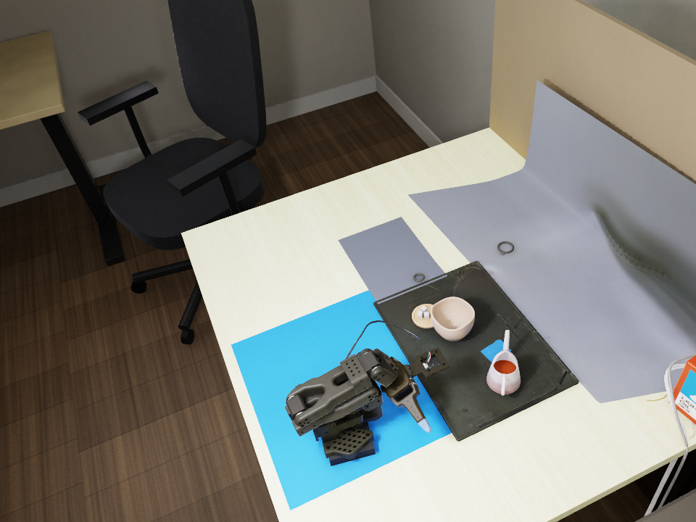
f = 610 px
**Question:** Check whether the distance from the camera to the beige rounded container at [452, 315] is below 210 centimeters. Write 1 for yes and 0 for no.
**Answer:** 1

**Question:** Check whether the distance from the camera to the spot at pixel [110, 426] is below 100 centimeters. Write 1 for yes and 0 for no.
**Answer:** 0

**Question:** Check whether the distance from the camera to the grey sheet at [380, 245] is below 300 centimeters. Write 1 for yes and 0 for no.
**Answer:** 1

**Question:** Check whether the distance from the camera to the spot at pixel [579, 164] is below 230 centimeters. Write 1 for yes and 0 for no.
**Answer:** 1

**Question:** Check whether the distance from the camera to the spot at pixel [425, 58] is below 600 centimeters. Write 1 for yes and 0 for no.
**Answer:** 1

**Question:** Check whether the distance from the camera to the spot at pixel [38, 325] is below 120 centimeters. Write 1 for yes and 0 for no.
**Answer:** 0

